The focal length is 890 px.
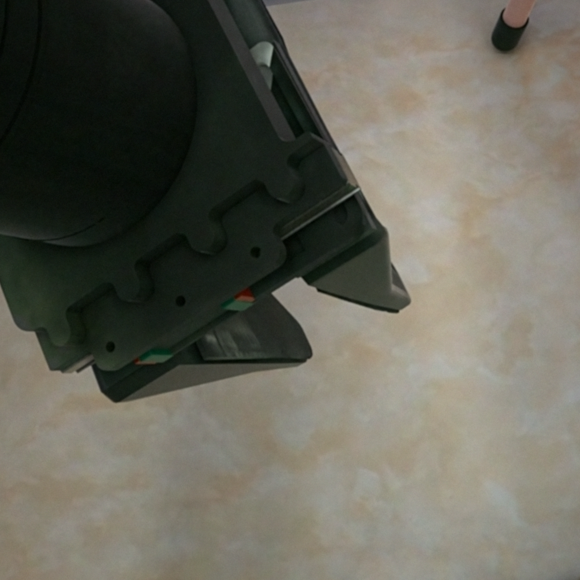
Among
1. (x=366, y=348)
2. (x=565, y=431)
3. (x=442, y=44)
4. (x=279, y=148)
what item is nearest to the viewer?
(x=279, y=148)

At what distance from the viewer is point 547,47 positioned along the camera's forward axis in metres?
0.594

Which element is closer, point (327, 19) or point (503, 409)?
point (503, 409)

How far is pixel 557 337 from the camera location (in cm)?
47.7

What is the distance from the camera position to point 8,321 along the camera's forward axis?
0.564 metres

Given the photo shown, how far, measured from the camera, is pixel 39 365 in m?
0.539

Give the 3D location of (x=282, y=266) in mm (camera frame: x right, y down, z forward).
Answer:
(-2, -5, 192)

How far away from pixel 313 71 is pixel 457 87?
10.3 centimetres

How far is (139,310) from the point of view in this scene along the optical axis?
192mm

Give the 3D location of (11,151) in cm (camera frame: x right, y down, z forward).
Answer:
(-4.6, -2.3, 14.6)

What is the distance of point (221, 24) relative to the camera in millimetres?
184

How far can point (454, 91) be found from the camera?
590 mm

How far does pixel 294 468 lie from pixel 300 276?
11.26 inches

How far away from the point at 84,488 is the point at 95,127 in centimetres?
36.5

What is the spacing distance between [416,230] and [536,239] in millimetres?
70

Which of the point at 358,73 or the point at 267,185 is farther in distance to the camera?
the point at 358,73

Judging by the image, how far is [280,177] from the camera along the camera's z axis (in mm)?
174
